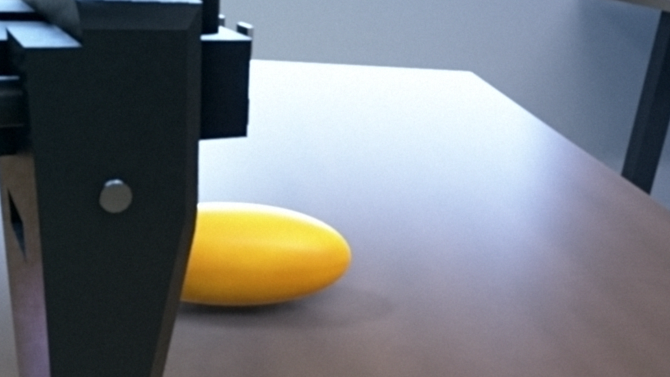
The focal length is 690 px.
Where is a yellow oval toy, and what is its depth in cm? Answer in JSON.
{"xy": [309, 251], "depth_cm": 14.5}
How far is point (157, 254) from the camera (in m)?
0.06
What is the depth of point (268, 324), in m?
0.15
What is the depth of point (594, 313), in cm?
16.2
